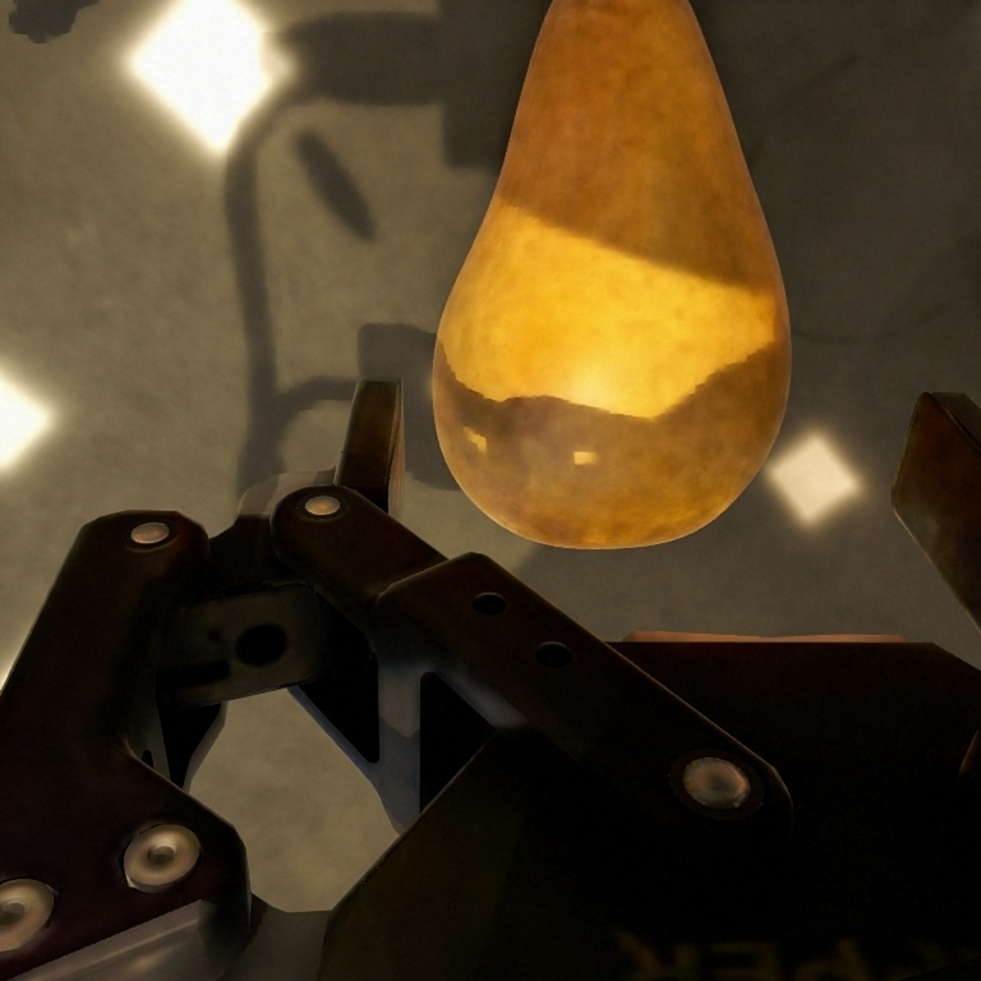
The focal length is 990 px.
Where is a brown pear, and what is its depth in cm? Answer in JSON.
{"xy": [590, 327], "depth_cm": 15.3}
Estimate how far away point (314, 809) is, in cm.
28.6
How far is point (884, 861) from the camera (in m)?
0.08
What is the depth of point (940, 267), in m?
0.21
